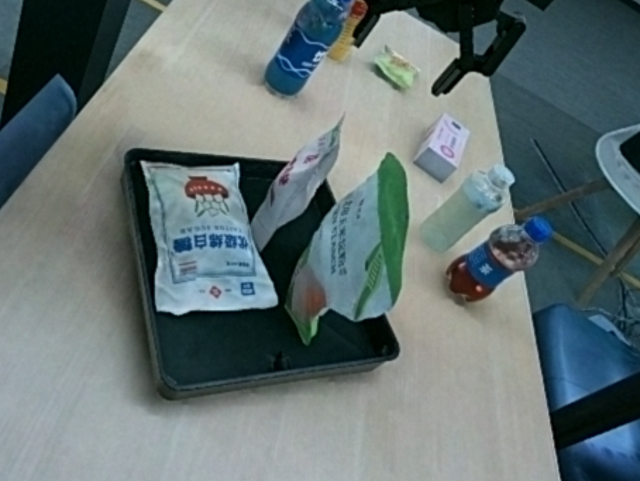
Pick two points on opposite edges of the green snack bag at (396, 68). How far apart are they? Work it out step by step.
Physical size ≈ 8.3 cm
Edges: (379, 55), (412, 79)
Size in pixels = √((412 − 379)² + (79 − 55)²) = 41 px
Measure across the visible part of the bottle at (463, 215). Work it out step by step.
Physical size ≈ 5.1 cm
Edges: (447, 199), (474, 226)
Size in pixels = √((474 − 447)² + (226 − 199)²) = 38 px
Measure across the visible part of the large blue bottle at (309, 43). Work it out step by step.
Physical size ≈ 6.7 cm
Edges: (288, 31), (326, 53)
Size in pixels = √((326 − 288)² + (53 − 31)²) = 44 px
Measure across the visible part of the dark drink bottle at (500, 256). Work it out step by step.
Physical size ≈ 13.1 cm
Edges: (452, 292), (528, 236)
Size in pixels = √((528 − 452)² + (292 − 236)²) = 94 px
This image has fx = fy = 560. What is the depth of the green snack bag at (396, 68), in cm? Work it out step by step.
Depth = focal length × physical size / size in pixels = 560 × 8.3 / 41 = 113.4 cm
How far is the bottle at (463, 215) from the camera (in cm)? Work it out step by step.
Depth = focal length × physical size / size in pixels = 560 × 5.1 / 38 = 75.2 cm
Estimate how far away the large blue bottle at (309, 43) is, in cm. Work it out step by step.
Depth = focal length × physical size / size in pixels = 560 × 6.7 / 44 = 85.3 cm
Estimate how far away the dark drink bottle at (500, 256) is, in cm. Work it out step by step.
Depth = focal length × physical size / size in pixels = 560 × 13.1 / 94 = 78.0 cm
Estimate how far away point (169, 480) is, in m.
0.471
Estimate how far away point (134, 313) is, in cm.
55.4
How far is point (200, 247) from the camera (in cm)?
58.7
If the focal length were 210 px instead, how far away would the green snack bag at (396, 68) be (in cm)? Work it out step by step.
Depth = focal length × physical size / size in pixels = 210 × 8.3 / 41 = 42.5 cm
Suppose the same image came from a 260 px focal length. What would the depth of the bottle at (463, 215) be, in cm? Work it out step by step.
Depth = focal length × physical size / size in pixels = 260 × 5.1 / 38 = 34.9 cm
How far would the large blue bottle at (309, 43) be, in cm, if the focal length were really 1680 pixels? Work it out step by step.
Depth = focal length × physical size / size in pixels = 1680 × 6.7 / 44 = 255.8 cm
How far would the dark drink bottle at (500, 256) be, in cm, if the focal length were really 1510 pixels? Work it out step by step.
Depth = focal length × physical size / size in pixels = 1510 × 13.1 / 94 = 210.4 cm
